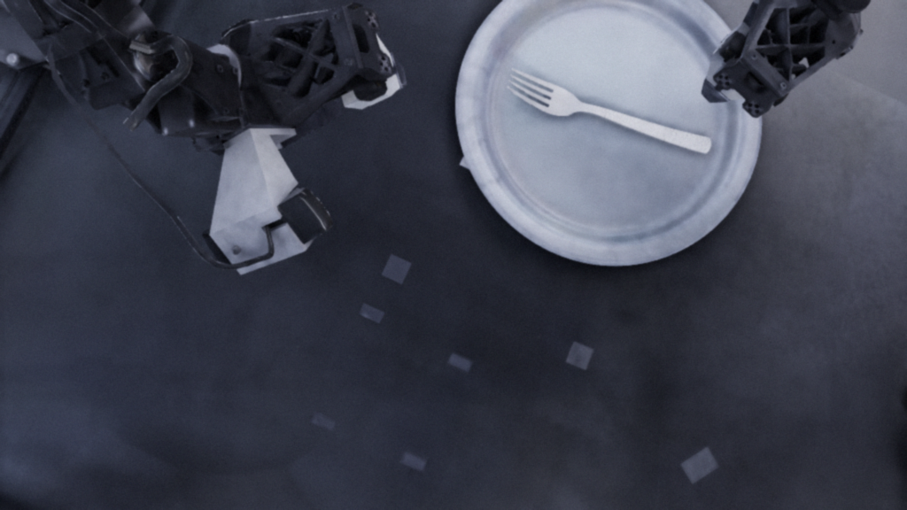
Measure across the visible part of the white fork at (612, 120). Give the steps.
Real size ≈ 17.7 cm
Endpoints: (513, 85), (705, 153)
Size in pixels = sqrt((705 - 513)^2 + (153 - 85)^2) = 204 px
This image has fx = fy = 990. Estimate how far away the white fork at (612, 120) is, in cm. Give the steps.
Distance = focal length * real size / size in pixels = 990 * 17.7 / 204 = 85.9 cm
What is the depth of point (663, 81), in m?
0.87
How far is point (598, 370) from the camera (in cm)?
83.4
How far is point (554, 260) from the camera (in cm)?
84.3
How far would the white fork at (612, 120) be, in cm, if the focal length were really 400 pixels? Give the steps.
Distance = focal length * real size / size in pixels = 400 * 17.7 / 204 = 34.7 cm
